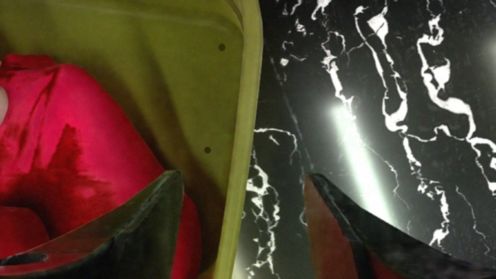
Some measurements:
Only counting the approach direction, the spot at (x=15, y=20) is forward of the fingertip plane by 23.1 cm.
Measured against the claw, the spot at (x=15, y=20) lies left.
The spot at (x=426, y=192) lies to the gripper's right.
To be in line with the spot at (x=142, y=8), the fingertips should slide 9.0 cm to the left.
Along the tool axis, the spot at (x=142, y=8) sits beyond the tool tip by 22.5 cm.
